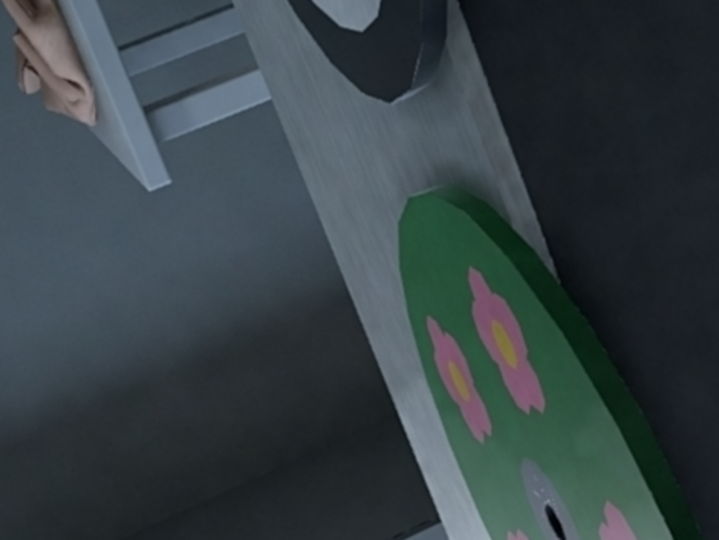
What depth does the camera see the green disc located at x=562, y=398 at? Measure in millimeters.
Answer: 239 mm.
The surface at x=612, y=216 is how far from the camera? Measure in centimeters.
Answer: 24.5 cm.
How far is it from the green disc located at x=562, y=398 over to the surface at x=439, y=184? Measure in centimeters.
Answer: 4.9 cm.
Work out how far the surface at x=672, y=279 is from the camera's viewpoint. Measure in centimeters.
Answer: 24.9 cm.
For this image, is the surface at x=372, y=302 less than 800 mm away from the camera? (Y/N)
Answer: Y.
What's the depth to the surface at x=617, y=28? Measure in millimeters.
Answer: 242 mm.
